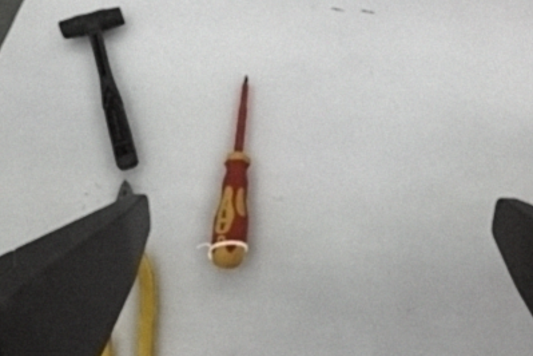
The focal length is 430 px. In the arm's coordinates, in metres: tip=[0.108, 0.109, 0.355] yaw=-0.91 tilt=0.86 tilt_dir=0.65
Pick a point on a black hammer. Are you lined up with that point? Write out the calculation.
Black hammer: at (116, 111)
Going straight down, the gripper lands at: (294, 325)
Offset right in the image ≈ -0.181 m
Offset up in the image ≈ 0.194 m
Image right, in the arm's axes = (cos(yaw), sin(yaw)) = (cos(-0.91), sin(-0.91)) = (0.614, -0.790)
Image up, in the arm's axes = (-sin(yaw), cos(yaw)) = (0.790, 0.614)
Move = offset right · image right + offset up · image up = -0.181 · (0.614, -0.790) + 0.194 · (0.790, 0.614) = (0.042, 0.262) m
New position = tip + move = (0.108, 0.109) + (0.042, 0.262) = (0.150, 0.371) m
Length of the move = √(0.042² + 0.262²) = 0.265 m
Lined up (within 0.02 m)? 0.265 ≥ 0.02, so no
